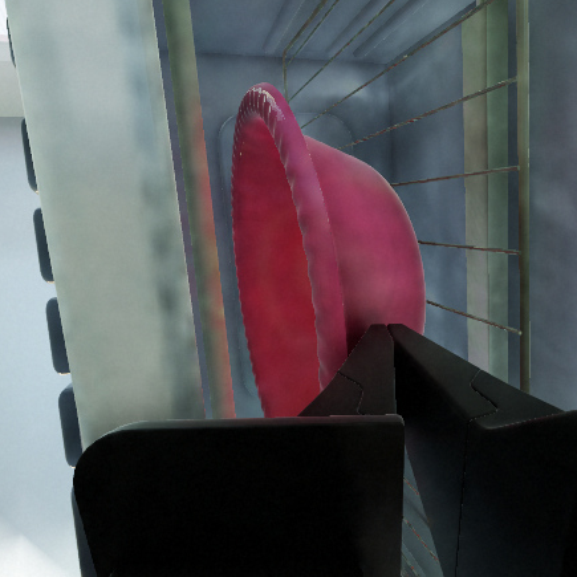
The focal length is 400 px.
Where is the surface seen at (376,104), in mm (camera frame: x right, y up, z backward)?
(65, 136, -277)

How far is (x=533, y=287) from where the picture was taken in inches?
7.15

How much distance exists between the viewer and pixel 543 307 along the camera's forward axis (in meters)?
0.178

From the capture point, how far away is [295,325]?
0.211 m

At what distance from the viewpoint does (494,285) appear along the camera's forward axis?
0.182 meters

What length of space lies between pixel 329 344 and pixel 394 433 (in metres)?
0.056

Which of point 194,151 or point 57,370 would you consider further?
point 194,151

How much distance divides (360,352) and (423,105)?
0.713 ft

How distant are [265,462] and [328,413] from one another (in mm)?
25

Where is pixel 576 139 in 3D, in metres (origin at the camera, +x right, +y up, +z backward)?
(0.120, 0.061, -0.148)

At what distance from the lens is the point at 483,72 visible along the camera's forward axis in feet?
0.535

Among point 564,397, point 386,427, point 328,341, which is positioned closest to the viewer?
point 386,427

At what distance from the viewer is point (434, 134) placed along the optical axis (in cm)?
23.5

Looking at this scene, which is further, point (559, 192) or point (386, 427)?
point (559, 192)

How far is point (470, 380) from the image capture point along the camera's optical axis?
6.6 centimetres

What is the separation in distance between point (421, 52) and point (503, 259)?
0.148 m

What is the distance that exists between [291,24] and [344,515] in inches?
9.36

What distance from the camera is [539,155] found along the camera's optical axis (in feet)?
0.544

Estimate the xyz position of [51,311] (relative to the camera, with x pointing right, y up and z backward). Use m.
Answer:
(-0.059, -0.005, -0.108)

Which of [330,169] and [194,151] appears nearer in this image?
[330,169]

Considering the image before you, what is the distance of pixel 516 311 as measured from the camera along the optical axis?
0.195 metres

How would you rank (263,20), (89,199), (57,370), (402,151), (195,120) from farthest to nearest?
(402,151)
(263,20)
(195,120)
(57,370)
(89,199)

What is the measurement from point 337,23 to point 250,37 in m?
0.052
